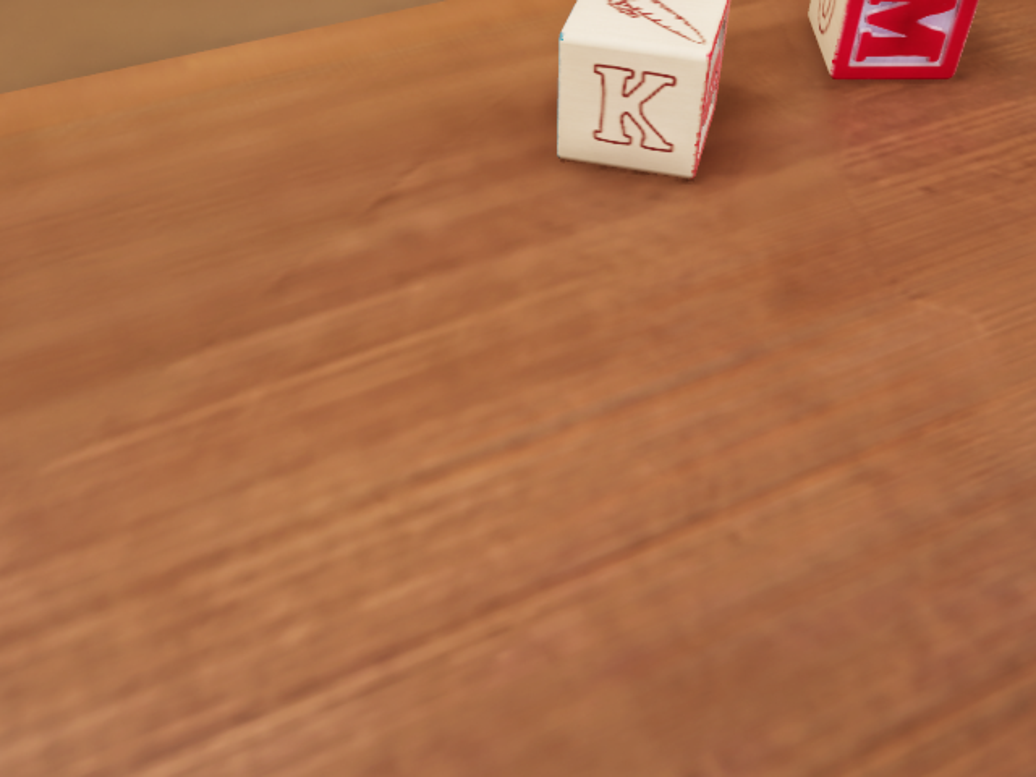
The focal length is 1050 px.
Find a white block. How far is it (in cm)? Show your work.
Position in the image: (622, 76)
Opposite edges: (558, 68), (716, 90)
Apparent size = sqrt((716 - 558)^2 + (90 - 68)^2) = 160 px
Actual size ≈ 3.5 cm
Depth = focal length * actual size / apparent size = 1050 * 3.5 / 160 = 23.0 cm
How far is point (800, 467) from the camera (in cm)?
17.0
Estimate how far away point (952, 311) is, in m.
0.194
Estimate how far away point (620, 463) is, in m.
0.170
